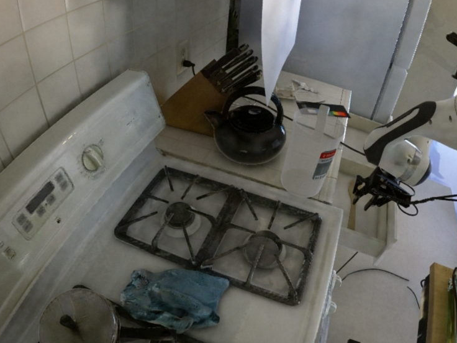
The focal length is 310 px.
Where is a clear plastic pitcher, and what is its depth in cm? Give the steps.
Position in the image: (310, 125)
Opposite edges: (303, 197), (323, 105)
Span in the image = sqrt((323 - 303)^2 + (197 - 105)^2) = 94 px
Real span: about 24.7 cm
Distance from the camera = focal length * real span / span in the image = 310 * 24.7 / 94 = 81.5 cm
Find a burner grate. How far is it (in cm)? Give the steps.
Position in the image: (307, 260)
Opposite edges: (217, 230), (312, 262)
Span in the image = sqrt((312 - 217)^2 + (262 - 230)^2) = 100 px
Real span: about 23.1 cm
Distance from the camera = focal length * real span / span in the image = 310 * 23.1 / 100 = 71.6 cm
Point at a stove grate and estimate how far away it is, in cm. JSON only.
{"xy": [215, 225], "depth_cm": 71.6}
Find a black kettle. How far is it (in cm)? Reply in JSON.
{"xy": [235, 138], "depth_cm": 80.6}
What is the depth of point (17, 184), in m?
0.41
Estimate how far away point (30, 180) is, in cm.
43.7
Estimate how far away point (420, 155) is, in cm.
64.4
